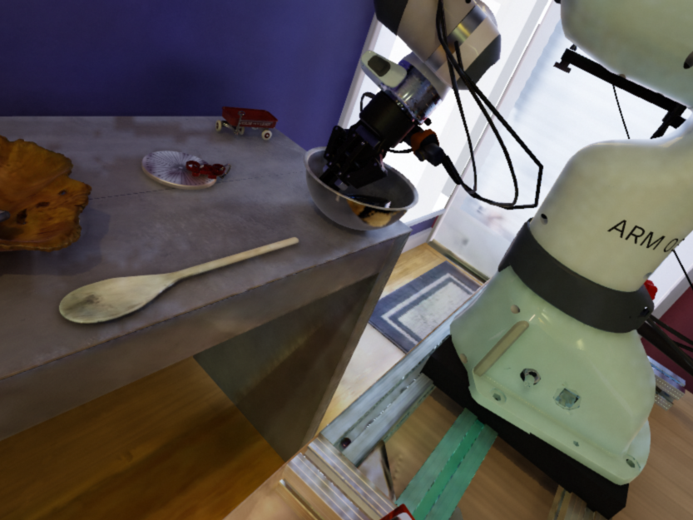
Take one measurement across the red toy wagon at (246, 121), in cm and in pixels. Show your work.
True size: about 9.7 cm
Endpoints: (223, 117), (275, 126)
Size in the image = sqrt((275 - 223)^2 + (126 - 117)^2) = 53 px
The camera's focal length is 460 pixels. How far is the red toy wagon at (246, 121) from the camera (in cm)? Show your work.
Depth = focal length * true size / size in the image = 460 * 9.7 / 53 = 84.2 cm
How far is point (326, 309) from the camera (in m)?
0.946
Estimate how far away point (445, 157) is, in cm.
74.9
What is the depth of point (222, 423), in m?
1.220
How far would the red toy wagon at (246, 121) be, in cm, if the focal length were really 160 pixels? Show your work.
Depth = focal length * true size / size in the image = 160 * 9.7 / 53 = 29.3 cm
